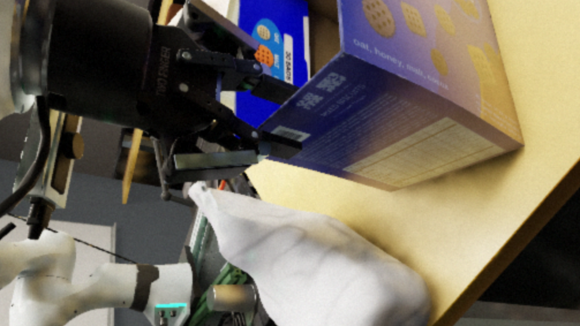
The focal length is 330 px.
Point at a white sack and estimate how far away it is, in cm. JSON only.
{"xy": [364, 321], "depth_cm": 31.5}
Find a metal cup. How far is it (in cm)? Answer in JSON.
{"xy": [230, 298], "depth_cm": 68.6}
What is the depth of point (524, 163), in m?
0.311
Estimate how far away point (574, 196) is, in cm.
85.0
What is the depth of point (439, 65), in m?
0.253
